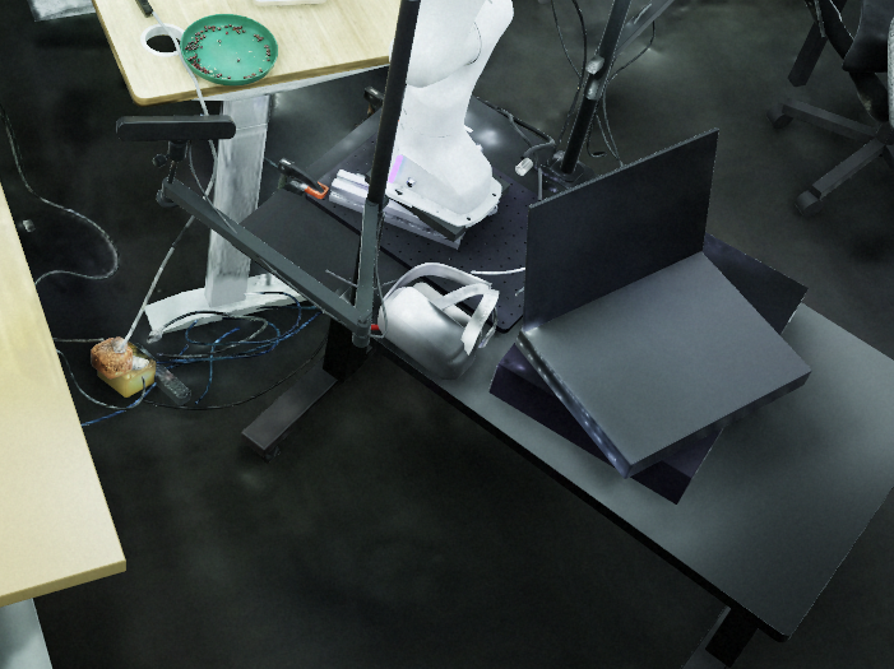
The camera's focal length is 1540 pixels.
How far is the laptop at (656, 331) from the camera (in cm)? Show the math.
Real size ~ 44.2 cm
Opposite edges: (593, 179), (701, 438)
Apparent size = sqrt((701 - 593)**2 + (438 - 179)**2) = 281 px
Distance from the camera = focal length * real size / apparent size = 1540 * 44.2 / 281 = 242.2 cm
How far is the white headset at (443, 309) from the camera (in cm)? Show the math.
Real size ~ 17.7 cm
Opposite edges: (409, 355), (470, 274)
Apparent size = sqrt((470 - 409)**2 + (355 - 274)**2) = 101 px
Distance from the camera = focal length * real size / apparent size = 1540 * 17.7 / 101 = 269.9 cm
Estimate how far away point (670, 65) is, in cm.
428.6
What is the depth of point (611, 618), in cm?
315.7
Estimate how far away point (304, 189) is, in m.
2.828
